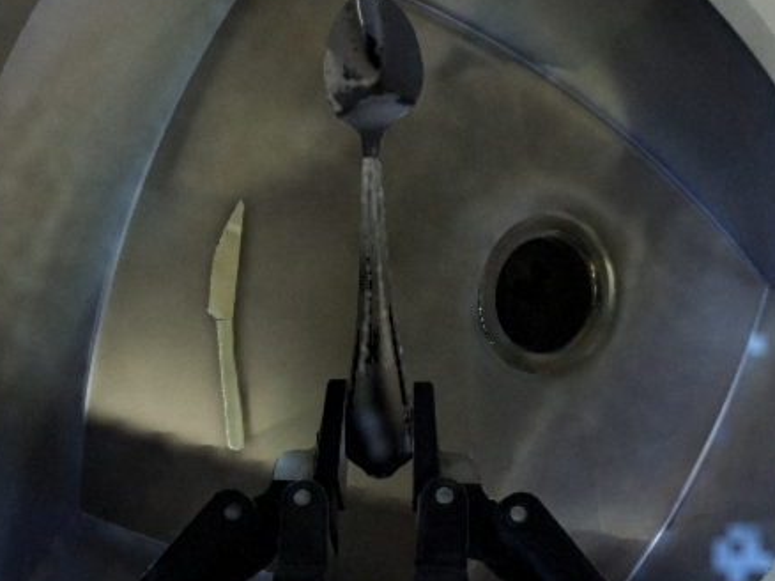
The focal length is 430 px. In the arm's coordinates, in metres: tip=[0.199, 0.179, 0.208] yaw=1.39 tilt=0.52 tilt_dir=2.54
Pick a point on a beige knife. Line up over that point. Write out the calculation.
Beige knife: at (225, 284)
Where the gripper would land: (344, 327)
Offset right in the image ≈ -0.068 m
Offset up in the image ≈ 0.030 m
Image right, in the arm's axes = (cos(yaw), sin(yaw)) = (cos(1.39), sin(1.39)) = (0.180, 0.984)
Image up, in the arm's axes = (-sin(yaw), cos(yaw)) = (-0.984, 0.180)
Move = offset right × image right + offset up × image up = -0.068 × (0.180, 0.984) + 0.030 × (-0.984, 0.180) = (-0.042, -0.062) m
Goal = tip + move = (0.199, 0.179) + (-0.042, -0.062) = (0.157, 0.117) m
Distance to move = √((-0.042)² + (-0.062)²) = 0.075 m
Lined up already (within 0.02 m)? 0.075 ≥ 0.02, so no
